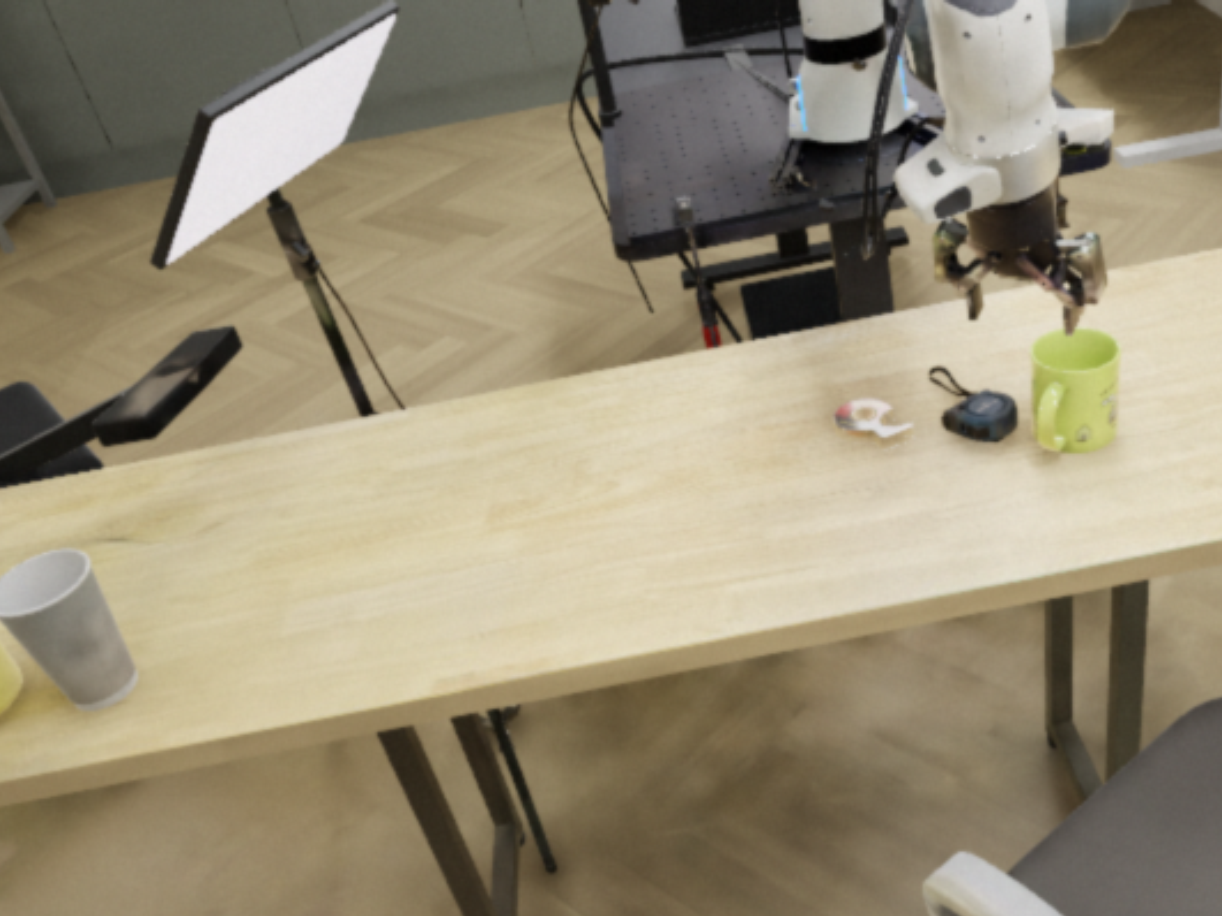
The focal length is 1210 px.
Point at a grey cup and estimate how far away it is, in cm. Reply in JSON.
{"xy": [58, 627], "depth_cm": 105.2}
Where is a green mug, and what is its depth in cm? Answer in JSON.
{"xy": [1082, 373], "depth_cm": 114.4}
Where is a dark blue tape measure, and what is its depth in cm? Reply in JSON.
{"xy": [972, 413], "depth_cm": 122.4}
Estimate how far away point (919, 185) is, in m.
0.976
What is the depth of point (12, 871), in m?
1.882
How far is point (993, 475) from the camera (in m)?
1.192
